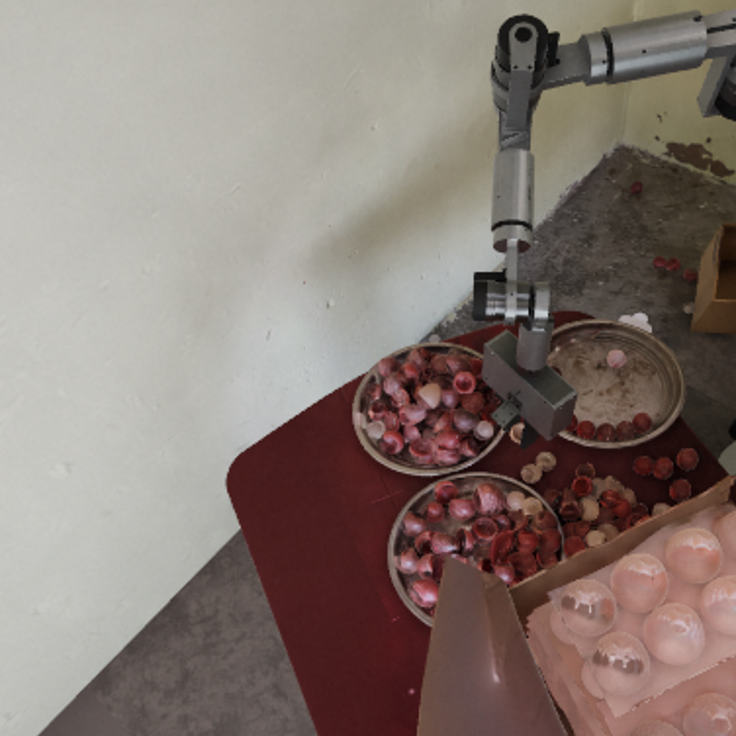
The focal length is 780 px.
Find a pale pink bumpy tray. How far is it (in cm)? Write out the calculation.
Pixel: (713, 562)
Edges: (659, 530), (726, 659)
Size in pixels = √((726 - 659)² + (659 - 530)²) = 145 px
True size ≈ 16.7 cm
Depth = focal length · true size / size in pixels = 780 · 16.7 / 145 = 89.8 cm
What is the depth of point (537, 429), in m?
1.100
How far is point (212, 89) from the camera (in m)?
1.317
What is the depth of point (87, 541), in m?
1.621
